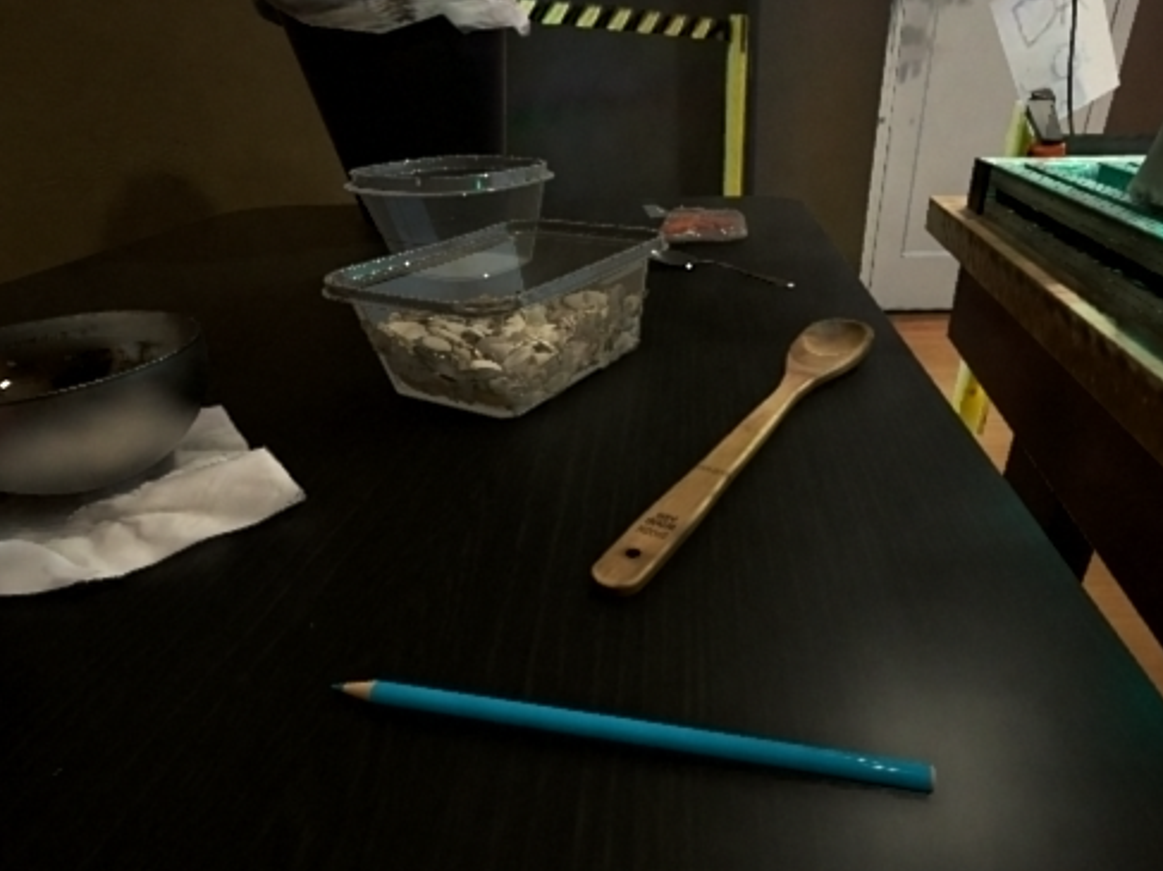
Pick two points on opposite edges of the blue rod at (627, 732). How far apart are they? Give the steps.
Real span ≈ 17.3 cm
Edge pixels: (334, 688), (935, 780)
Apparent span = sqrt((935 - 334)^2 + (780 - 688)^2) = 608 px
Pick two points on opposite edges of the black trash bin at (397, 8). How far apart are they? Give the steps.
Real span ≈ 25.1 cm
Edge pixels: (296, 57), (527, 17)
Apparent span = sqrt((527 - 296)^2 + (57 - 17)^2) = 234 px
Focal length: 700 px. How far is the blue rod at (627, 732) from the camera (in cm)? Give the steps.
Depth = focal length * real span / apparent span = 700 * 17.3 / 608 = 19.9 cm
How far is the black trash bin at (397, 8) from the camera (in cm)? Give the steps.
Depth = focal length * real span / apparent span = 700 * 25.1 / 234 = 75.1 cm
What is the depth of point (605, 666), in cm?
22.3
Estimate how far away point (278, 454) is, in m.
0.35
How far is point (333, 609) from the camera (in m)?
0.25
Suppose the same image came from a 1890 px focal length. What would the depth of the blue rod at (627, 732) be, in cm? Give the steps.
Depth = focal length * real span / apparent span = 1890 * 17.3 / 608 = 53.8 cm
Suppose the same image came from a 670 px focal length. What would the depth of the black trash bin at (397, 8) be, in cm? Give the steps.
Depth = focal length * real span / apparent span = 670 * 25.1 / 234 = 71.9 cm
